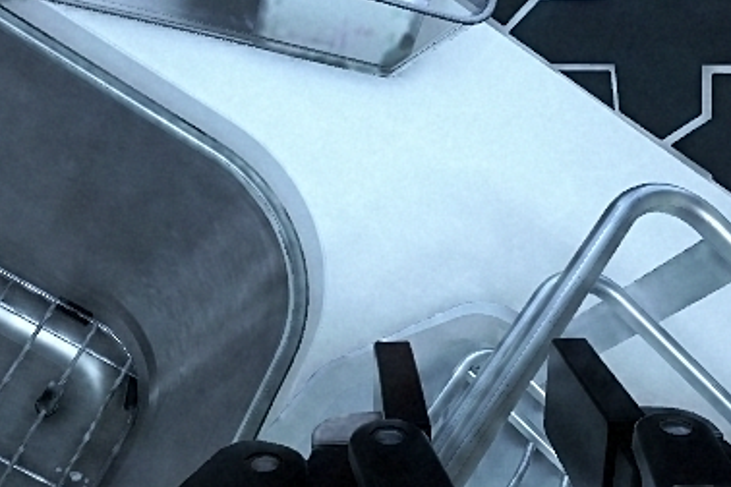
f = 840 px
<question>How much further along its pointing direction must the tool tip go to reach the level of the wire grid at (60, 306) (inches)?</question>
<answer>13.2 in</answer>
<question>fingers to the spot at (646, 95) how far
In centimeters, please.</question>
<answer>30.8 cm</answer>
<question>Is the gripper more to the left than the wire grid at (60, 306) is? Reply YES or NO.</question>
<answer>NO</answer>
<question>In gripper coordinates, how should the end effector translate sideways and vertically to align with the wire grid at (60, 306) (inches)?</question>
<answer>7.6 in to the left, then 4.1 in down</answer>
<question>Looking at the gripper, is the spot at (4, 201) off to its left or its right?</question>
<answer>left</answer>
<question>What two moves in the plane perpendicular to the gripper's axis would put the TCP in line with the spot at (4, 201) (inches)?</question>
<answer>8.0 in to the left, then 1.2 in down</answer>
